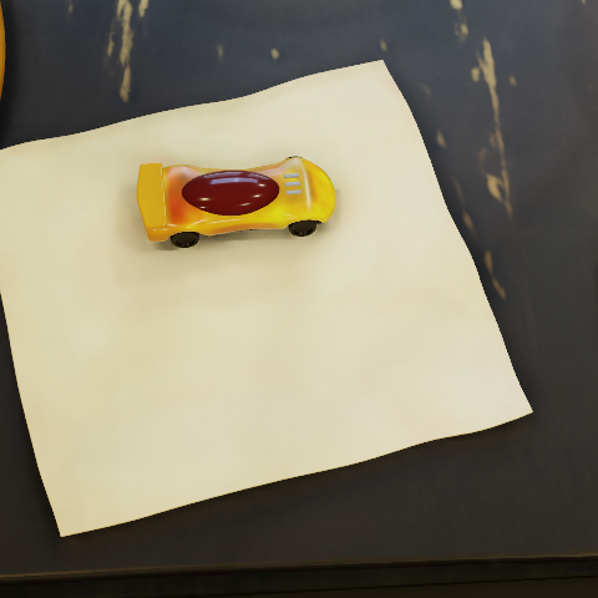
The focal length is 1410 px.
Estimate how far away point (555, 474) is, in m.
0.479
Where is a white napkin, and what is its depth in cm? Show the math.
Pixel: (188, 403)
Endpoints: (11, 349), (459, 233)
Apparent size = √((459 - 11)² + (349 - 233)²) = 463 px
Physical size ≈ 16.6 cm
Depth = focal length × physical size / apparent size = 1410 × 16.6 / 463 = 50.6 cm
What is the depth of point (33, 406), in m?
0.479
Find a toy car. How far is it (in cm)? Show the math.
Pixel: (293, 194)
Endpoints: (138, 206), (336, 197)
Apparent size = √((336 - 138)² + (206 - 197)²) = 198 px
Physical size ≈ 7.2 cm
Depth = focal length × physical size / apparent size = 1410 × 7.2 / 198 = 51.3 cm
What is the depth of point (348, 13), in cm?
58.2
